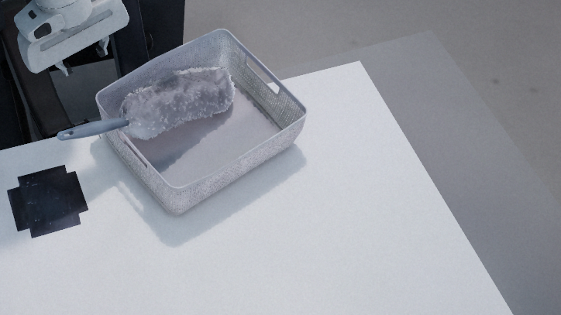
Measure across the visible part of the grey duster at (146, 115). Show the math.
Real span ≈ 10.5 cm
Edge pixels: (137, 88), (154, 136)
Apparent span = √((154 − 137)² + (136 − 88)²) = 51 px
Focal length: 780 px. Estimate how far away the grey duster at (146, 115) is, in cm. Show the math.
Distance = focal length × real span / apparent span = 780 × 10.5 / 51 = 160.6 cm
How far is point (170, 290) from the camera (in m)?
1.439
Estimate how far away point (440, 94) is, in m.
2.694
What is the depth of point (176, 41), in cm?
231.9
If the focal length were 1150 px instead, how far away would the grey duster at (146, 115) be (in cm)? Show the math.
Distance = focal length × real span / apparent span = 1150 × 10.5 / 51 = 236.8 cm
